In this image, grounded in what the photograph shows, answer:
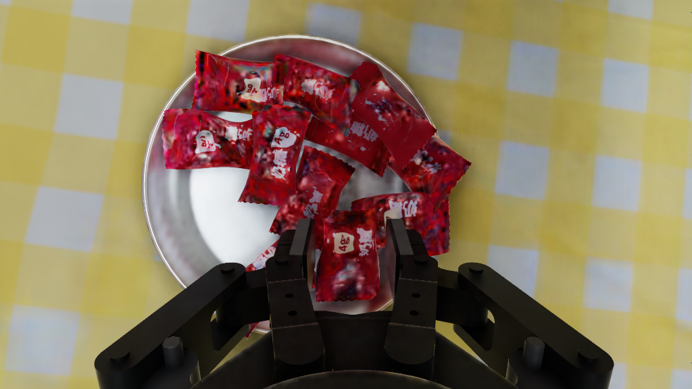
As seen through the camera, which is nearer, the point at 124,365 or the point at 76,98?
the point at 124,365

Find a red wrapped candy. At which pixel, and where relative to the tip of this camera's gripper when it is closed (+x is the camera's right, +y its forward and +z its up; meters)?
(340, 258), offset (-0.005, 0.003, -0.007)

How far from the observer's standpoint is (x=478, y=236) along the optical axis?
0.246m

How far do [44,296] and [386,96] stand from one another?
0.585ft

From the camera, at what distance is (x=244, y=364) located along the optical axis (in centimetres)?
12.2

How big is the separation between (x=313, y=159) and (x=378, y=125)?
1.38 inches

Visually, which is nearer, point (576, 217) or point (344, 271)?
point (344, 271)

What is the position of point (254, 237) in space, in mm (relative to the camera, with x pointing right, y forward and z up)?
(-44, 228, -20)

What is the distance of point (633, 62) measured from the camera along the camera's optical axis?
26.6cm

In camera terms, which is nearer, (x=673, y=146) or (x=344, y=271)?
(x=344, y=271)

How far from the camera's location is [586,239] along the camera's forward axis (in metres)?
0.255

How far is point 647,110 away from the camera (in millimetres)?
265

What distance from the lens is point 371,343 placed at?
5.12 inches

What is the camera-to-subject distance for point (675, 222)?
0.862ft

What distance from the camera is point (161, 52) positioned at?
0.756ft

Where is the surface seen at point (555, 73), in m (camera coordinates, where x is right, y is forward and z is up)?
(0.113, 0.259, 0.065)

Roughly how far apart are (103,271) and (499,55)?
0.224m

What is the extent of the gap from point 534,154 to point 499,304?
0.132 meters
